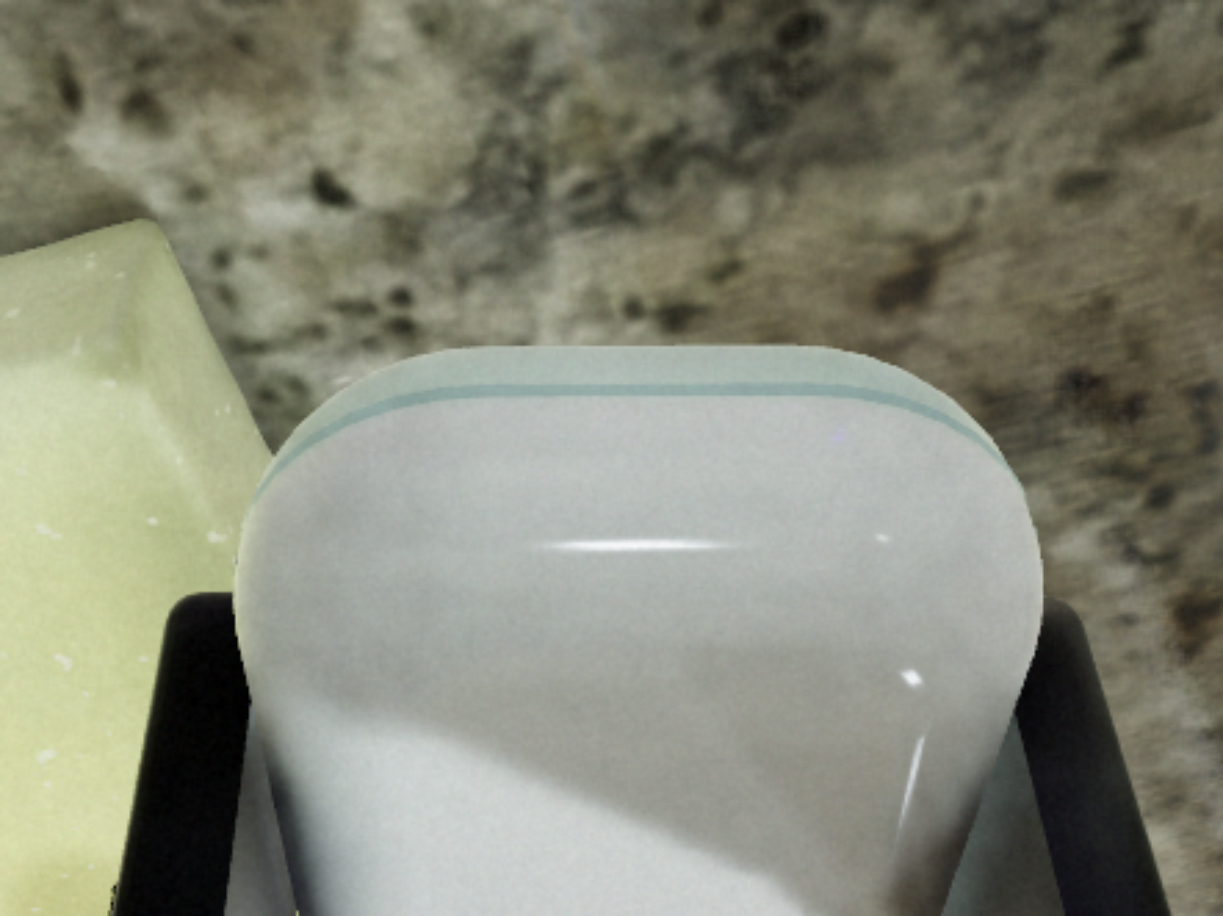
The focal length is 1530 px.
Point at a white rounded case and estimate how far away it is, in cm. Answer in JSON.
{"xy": [742, 729], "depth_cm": 7.9}
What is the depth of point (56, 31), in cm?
12.8
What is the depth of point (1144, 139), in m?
0.136
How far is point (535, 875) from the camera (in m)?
0.089
